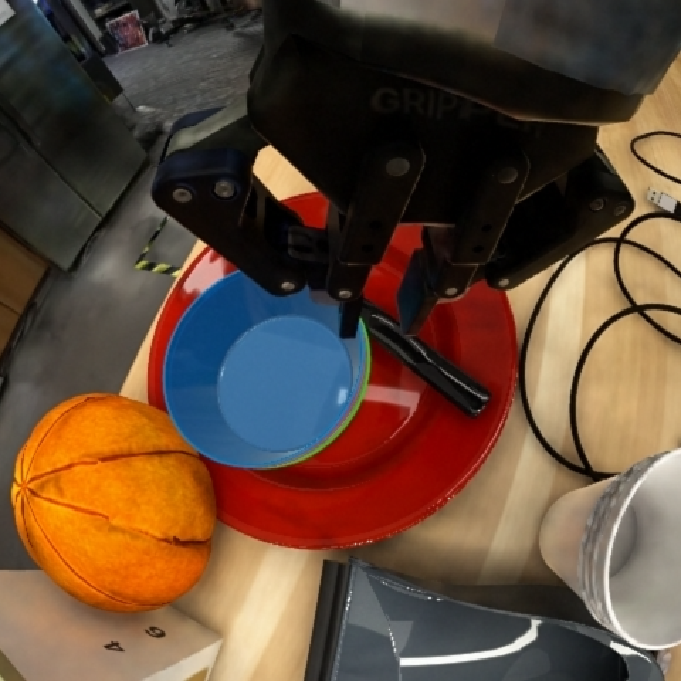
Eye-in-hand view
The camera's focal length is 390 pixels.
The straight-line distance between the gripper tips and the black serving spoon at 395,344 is 6.3 centimeters.
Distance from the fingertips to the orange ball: 16.6 centimeters.
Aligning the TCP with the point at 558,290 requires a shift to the right.
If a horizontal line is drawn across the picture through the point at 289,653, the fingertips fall above it.
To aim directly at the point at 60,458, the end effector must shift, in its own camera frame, down.
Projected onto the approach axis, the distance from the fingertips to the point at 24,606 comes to 2.7 centimeters.
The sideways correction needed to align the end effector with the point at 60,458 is 15.6 centimeters left.
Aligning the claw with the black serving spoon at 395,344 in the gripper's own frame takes 2.2 centimeters right and 1.2 centimeters up.
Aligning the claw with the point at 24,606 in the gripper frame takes 18.3 centimeters left and 15.6 centimeters down.
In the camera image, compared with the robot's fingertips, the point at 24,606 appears lower.
